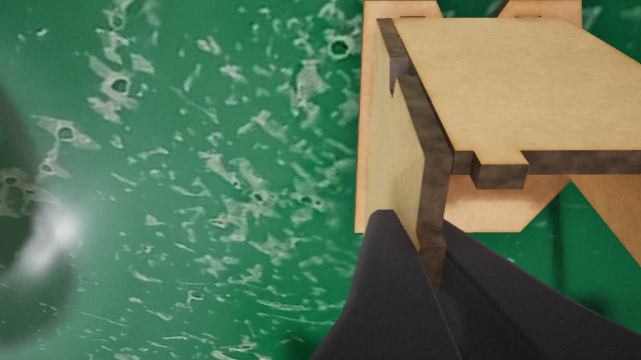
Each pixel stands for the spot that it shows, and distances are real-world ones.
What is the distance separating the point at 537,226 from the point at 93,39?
0.391 feet

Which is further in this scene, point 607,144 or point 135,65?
point 135,65

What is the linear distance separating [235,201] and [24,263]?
6.6 centimetres

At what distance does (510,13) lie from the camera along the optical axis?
9.6 centimetres

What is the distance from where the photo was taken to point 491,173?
4.9 centimetres

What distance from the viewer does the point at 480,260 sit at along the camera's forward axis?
0.051 m

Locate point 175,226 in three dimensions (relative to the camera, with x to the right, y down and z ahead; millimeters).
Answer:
(-39, 13, 136)

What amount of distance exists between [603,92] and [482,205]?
0.058m

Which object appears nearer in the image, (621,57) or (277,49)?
(621,57)

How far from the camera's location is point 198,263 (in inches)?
5.65

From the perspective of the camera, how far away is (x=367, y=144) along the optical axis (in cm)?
11.1

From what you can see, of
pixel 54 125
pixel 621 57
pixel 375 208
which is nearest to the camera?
pixel 621 57

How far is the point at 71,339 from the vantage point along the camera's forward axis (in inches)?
6.35

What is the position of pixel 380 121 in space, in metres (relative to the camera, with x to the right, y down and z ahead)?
(0.011, -0.010, 0.089)

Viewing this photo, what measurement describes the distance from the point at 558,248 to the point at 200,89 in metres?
0.105

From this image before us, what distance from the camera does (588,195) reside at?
0.102 metres

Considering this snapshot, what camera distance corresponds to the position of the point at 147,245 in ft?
0.459

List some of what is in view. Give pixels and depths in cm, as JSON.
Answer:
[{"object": "tan wooden structure", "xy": [408, 121], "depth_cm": 6.1}]
